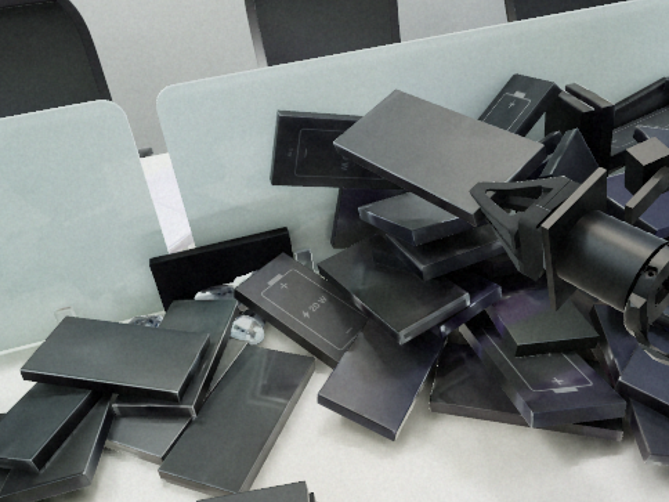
<question>the depth at the point at (x=614, y=257)? In centimeters, please. Round it.</question>
<answer>40</answer>
<question>the depth at the flat dark grey slab @ (x=407, y=136)? In centimeters, please. Round it.</question>
<answer>57</answer>
<question>the depth at the point at (x=420, y=368)? In centimeters, please. Round it.</question>
<answer>64</answer>
<question>the depth at the point at (x=220, y=444)? In centimeters, please. Round it.</question>
<answer>61</answer>
<question>the depth at the point at (x=314, y=130)? In centimeters, please. Round it.</question>
<answer>74</answer>
